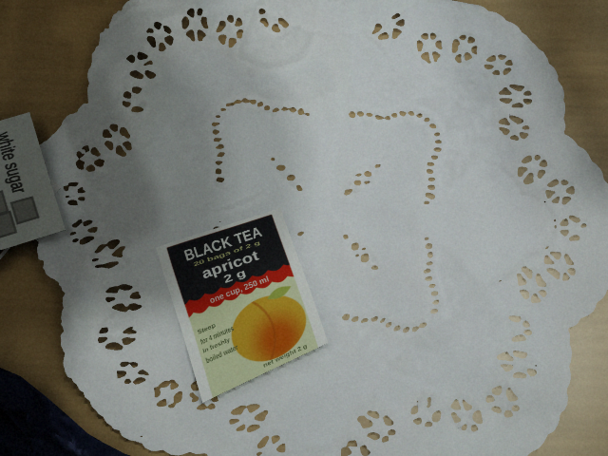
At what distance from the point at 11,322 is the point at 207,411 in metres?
0.089

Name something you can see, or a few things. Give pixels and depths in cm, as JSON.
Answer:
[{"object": "tea packet", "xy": [270, 309], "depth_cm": 47.6}, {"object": "white doily", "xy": [327, 396], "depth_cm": 46.9}]

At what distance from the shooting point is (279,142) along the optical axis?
50.2cm

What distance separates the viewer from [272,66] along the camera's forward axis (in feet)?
1.683

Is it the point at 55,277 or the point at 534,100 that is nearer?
the point at 55,277

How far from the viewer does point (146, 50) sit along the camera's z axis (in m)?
0.510

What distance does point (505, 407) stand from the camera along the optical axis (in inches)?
18.51

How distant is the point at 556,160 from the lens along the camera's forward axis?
1.654 feet

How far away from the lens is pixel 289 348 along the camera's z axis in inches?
18.58

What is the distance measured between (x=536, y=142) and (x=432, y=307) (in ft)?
0.290

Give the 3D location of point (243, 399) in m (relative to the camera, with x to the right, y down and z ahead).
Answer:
(-0.024, 0.069, 0.467)

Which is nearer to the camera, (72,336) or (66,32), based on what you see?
(72,336)

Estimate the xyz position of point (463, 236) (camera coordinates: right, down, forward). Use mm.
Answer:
(68, 3, 492)

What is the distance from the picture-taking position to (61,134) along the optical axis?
497 mm

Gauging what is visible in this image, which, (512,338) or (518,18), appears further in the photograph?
(518,18)

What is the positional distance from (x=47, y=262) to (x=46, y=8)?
0.120 m

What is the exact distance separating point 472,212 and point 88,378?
0.175 meters

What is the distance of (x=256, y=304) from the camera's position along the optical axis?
1.562ft
